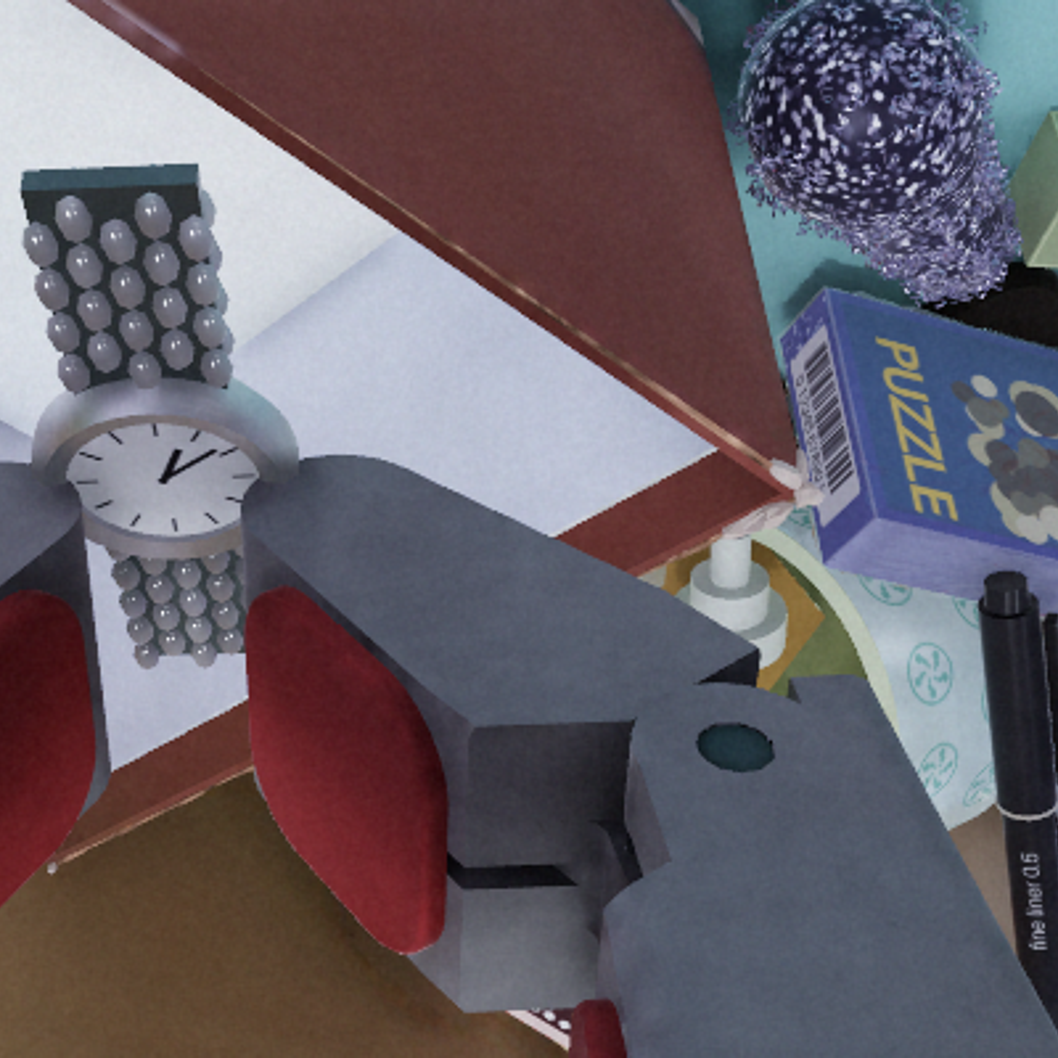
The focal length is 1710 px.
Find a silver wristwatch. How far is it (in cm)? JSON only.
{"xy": [107, 294], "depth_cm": 15.4}
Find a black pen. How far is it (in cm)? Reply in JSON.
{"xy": [1014, 636], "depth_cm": 31.9}
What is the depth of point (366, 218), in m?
0.34
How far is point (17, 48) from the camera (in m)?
0.31
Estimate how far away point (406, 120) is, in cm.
21.0
